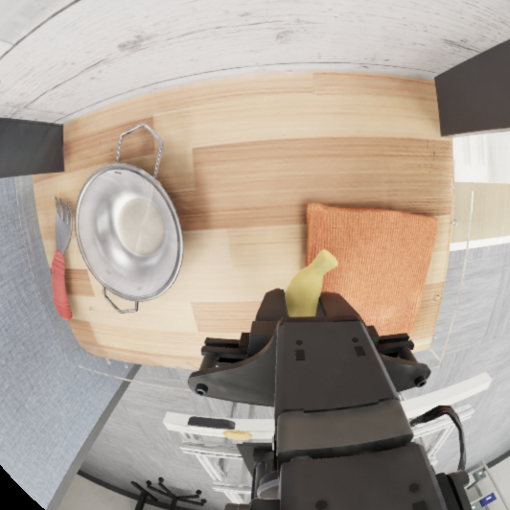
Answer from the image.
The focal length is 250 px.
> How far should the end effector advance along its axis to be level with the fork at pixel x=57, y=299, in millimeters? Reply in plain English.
The approach-axis offset between the TCP and the fork at pixel x=57, y=299 is 29 mm.
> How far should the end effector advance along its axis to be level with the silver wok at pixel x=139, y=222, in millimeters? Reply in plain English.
The approach-axis offset between the TCP and the silver wok at pixel x=139, y=222 is 44 mm.
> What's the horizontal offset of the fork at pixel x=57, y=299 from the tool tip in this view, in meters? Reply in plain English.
I need to move sideways to line up with the fork at pixel x=57, y=299, and the move is 0.24 m left.
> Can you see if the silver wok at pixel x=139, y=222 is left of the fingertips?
yes
